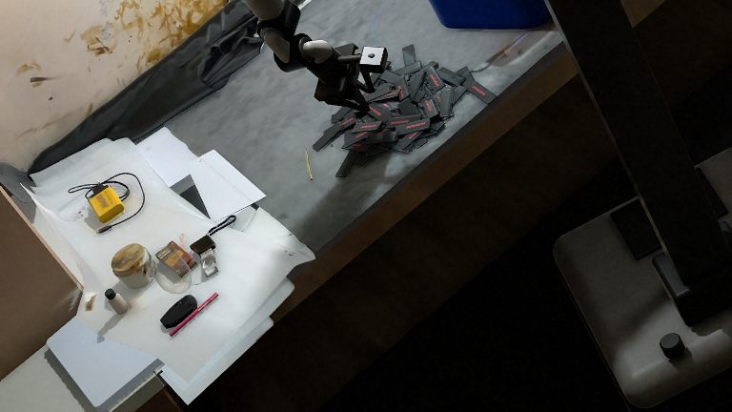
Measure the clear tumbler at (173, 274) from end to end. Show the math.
Physical size ≈ 8.8 cm
Edges: (155, 250), (186, 291)
Size in pixels = √((186 − 155)² + (291 − 250)²) = 51 px
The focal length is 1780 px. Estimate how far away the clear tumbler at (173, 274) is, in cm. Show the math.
Distance = focal length × physical size ÷ size in pixels = 1780 × 8.8 ÷ 51 = 307.1 cm
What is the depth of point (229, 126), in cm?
338.7
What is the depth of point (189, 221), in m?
3.197
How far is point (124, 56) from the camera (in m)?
3.541
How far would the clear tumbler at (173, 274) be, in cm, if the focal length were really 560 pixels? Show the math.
Distance = focal length × physical size ÷ size in pixels = 560 × 8.8 ÷ 51 = 96.6 cm
